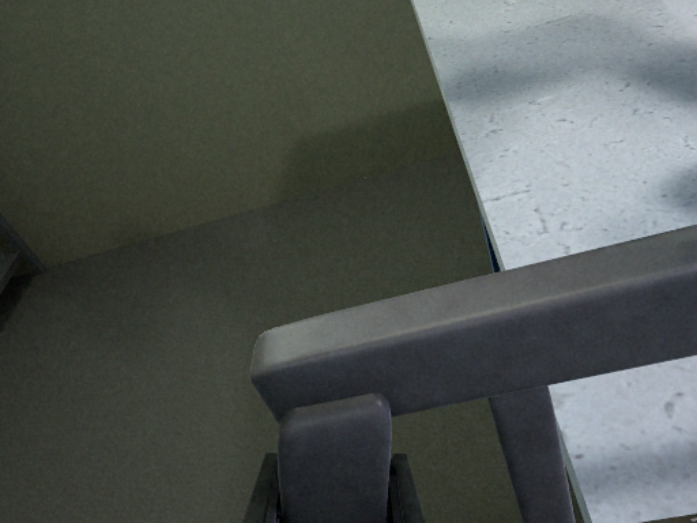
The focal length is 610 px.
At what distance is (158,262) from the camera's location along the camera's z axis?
6.279 feet

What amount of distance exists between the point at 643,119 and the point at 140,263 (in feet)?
5.76

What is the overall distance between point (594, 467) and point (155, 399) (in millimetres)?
1347

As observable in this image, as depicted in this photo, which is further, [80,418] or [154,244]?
[154,244]

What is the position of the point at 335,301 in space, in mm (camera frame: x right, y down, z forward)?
(-32, 100, 1513)

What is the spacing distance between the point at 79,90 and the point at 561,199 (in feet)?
5.47

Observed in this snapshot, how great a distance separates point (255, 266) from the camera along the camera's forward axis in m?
1.74

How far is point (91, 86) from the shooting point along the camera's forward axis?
170.8 cm

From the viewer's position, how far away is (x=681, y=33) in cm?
48.3

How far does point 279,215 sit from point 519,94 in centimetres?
145.3

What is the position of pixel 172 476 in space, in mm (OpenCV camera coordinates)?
(-365, 443, 1260)

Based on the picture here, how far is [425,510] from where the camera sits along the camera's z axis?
1037 millimetres

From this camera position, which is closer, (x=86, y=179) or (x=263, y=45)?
(x=263, y=45)

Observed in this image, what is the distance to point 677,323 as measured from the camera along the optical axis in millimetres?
119

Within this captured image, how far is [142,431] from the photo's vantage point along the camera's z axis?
1383 millimetres

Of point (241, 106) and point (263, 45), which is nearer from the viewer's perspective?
point (263, 45)

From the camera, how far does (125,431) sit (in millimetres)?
1399
